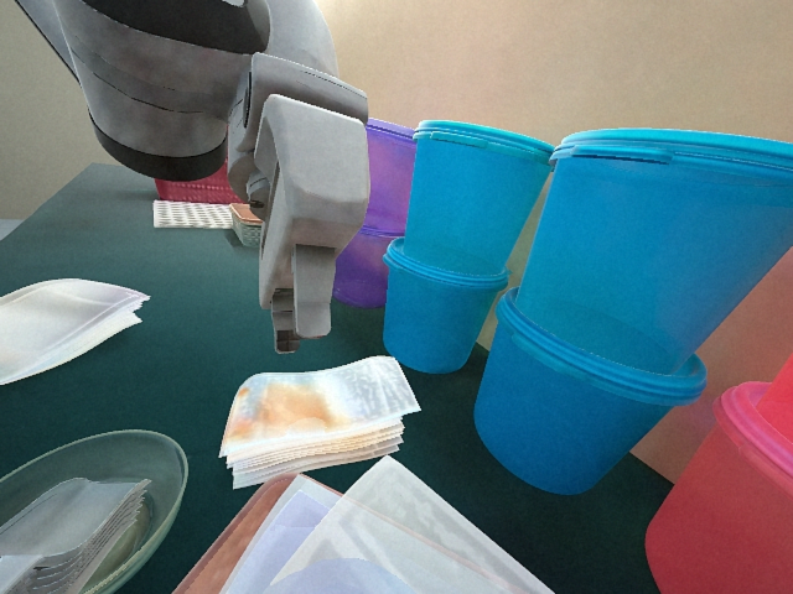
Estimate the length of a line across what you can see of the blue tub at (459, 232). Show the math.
Real span ~ 17.0 cm
Edge pixels: (459, 273), (486, 139)
Span in pixels = sqrt((486 - 459)**2 + (273 - 139)**2) = 137 px
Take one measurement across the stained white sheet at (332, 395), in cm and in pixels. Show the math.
Real span ~ 19.7 cm
Edge pixels: (232, 413), (407, 383)
Span in pixels = sqrt((407 - 232)**2 + (413 - 383)**2) = 178 px
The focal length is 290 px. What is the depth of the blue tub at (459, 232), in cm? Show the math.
Depth = focal length * real span / span in pixels = 290 * 17.0 / 137 = 36.0 cm
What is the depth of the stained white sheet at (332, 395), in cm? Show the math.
Depth = focal length * real span / span in pixels = 290 * 19.7 / 178 = 32.1 cm
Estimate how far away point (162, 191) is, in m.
1.177
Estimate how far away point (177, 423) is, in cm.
33.8
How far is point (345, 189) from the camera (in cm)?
13.2
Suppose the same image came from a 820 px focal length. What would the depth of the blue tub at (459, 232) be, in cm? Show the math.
Depth = focal length * real span / span in pixels = 820 * 17.0 / 137 = 101.8 cm
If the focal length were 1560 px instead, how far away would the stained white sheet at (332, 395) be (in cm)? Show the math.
Depth = focal length * real span / span in pixels = 1560 * 19.7 / 178 = 172.7 cm
